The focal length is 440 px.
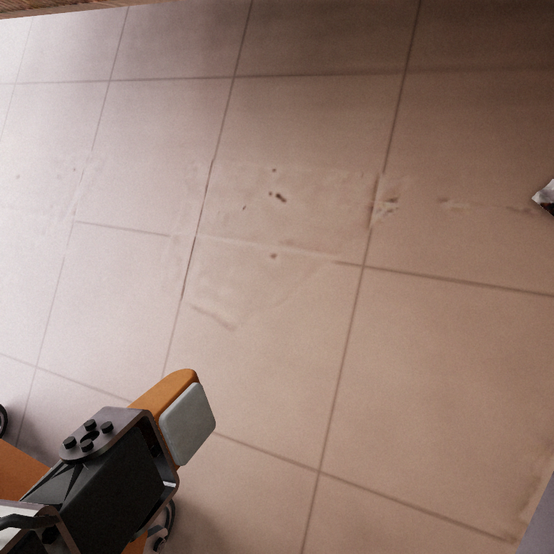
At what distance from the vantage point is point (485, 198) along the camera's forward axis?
601 mm

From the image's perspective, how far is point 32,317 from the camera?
3.006 feet

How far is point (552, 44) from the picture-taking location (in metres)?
0.60

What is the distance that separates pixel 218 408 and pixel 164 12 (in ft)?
2.59

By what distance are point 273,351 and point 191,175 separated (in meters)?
0.36

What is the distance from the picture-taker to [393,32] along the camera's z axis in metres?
0.69

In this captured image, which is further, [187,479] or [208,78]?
[208,78]

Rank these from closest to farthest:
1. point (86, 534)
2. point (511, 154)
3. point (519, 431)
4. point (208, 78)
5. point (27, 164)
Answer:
point (86, 534) < point (519, 431) < point (511, 154) < point (208, 78) < point (27, 164)

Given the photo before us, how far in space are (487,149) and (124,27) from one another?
2.578ft

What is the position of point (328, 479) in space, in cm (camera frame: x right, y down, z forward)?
(7.4, 29.2, 63.0)

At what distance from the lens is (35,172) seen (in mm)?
979

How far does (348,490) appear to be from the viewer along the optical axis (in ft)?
2.02

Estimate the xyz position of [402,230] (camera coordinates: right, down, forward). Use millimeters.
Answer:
(184, -68, 640)

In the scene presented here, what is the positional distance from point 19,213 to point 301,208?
67.8cm

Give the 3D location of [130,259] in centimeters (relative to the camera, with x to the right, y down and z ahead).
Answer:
(-28.1, -3.4, 83.5)

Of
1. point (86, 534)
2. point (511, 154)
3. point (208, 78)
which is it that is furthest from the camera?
point (208, 78)

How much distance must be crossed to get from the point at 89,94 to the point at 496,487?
1027 millimetres

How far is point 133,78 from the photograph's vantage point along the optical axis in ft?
2.95

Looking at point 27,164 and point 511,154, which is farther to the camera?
point 27,164

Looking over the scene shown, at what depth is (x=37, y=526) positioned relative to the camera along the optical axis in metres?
0.11

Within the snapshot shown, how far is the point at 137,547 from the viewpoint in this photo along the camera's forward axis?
54.8cm

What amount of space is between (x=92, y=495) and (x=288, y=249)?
1.949 feet
